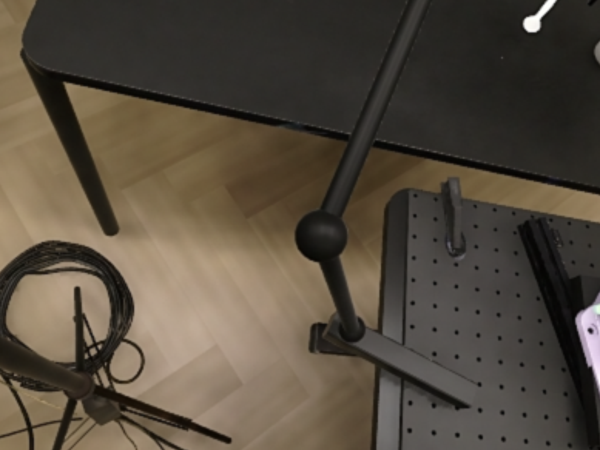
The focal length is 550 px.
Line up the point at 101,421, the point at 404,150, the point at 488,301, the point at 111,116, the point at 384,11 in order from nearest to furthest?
the point at 488,301, the point at 404,150, the point at 384,11, the point at 101,421, the point at 111,116

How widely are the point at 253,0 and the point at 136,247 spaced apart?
2.630 feet

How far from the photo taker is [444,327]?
0.697m

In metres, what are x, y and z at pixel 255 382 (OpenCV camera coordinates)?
(-0.108, 0.389, 1.392)

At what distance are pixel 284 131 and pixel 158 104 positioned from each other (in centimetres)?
37.1

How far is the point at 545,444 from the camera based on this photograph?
0.670m

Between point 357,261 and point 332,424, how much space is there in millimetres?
431

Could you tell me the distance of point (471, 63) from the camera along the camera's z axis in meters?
0.895

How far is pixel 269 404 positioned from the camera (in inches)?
54.36

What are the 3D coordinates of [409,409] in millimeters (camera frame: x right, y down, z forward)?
(131, 217, 656)

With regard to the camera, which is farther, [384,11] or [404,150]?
[384,11]

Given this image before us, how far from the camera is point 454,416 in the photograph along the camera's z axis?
2.172ft

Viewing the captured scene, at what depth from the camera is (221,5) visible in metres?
0.840

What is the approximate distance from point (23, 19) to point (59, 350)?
3.139 ft

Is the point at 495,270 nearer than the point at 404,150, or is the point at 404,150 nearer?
the point at 495,270

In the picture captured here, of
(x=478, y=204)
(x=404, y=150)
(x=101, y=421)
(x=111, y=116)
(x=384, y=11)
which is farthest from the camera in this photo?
(x=111, y=116)

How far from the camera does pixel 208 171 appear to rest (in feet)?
5.108

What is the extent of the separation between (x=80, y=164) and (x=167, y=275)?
45.6 centimetres

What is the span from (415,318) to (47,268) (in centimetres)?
103.6

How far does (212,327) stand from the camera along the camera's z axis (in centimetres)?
141.8

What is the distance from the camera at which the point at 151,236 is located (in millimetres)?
1468

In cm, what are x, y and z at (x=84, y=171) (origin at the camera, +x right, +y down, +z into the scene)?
(-41.7, -10.5, 109.4)

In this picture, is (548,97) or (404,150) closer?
(404,150)
